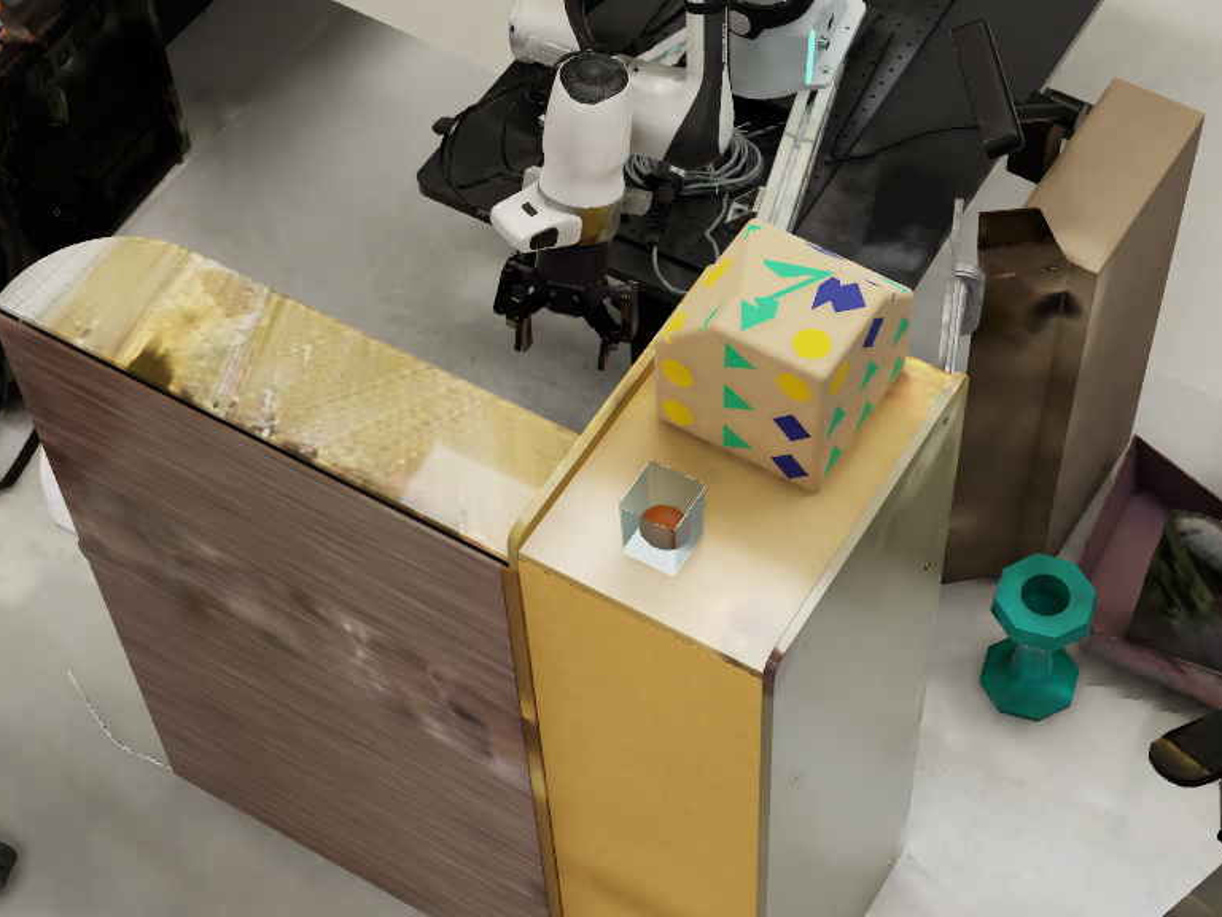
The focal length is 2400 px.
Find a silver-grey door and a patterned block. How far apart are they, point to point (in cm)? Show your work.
Silver-grey door: pixel (955, 319), depth ~ 241.3 cm
Patterned block: pixel (778, 314), depth ~ 213.1 cm
Gap across the image ~ 19.1 cm
Depth gap = 241.3 - 213.1 = 28.2 cm
Total distance = sqrt(gap across the image**2 + depth gap**2) = sqrt(19.1**2 + 28.2**2) = 34.1 cm
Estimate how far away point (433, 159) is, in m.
2.899
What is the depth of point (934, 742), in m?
3.222
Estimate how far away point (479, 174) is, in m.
2.884
